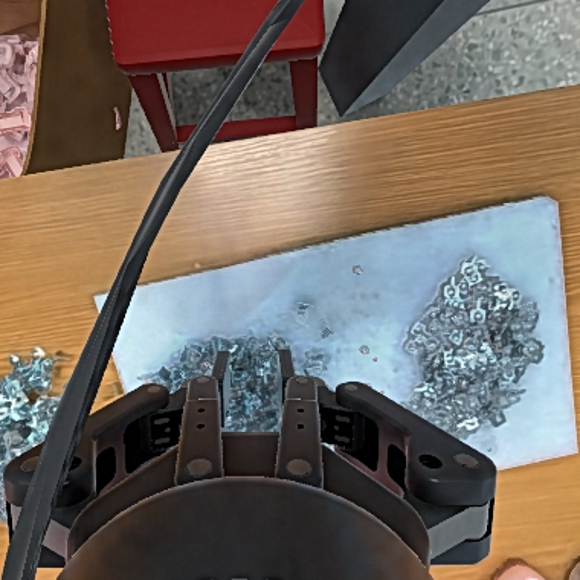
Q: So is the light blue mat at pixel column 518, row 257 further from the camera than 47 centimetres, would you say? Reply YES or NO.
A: NO.
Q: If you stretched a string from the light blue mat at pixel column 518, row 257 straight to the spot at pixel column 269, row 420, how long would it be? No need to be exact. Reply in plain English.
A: The light blue mat at pixel column 518, row 257 and the spot at pixel column 269, row 420 sit about 20 centimetres from each other.
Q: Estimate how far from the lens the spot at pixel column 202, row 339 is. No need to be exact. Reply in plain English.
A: Looking through the camera, the spot at pixel column 202, row 339 is about 26 centimetres away.
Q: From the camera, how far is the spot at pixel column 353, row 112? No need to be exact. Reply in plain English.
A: Looking through the camera, the spot at pixel column 353, row 112 is about 92 centimetres away.
